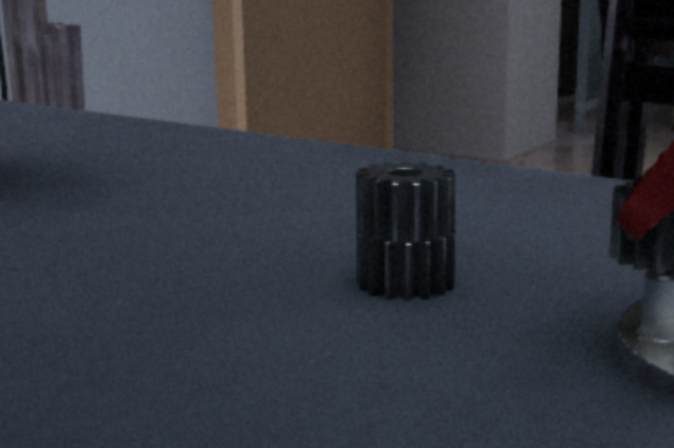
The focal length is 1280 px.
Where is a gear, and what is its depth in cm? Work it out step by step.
Location: (408, 203)
Edge pixels: (356, 202), (455, 202)
Size in pixels = 455 - 356 = 99 px
Physical size ≈ 4.2 cm
Depth = focal length × physical size / size in pixels = 1280 × 4.2 / 99 = 54.3 cm
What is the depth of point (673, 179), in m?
0.44
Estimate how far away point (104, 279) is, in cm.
55.6
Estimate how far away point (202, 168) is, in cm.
75.9
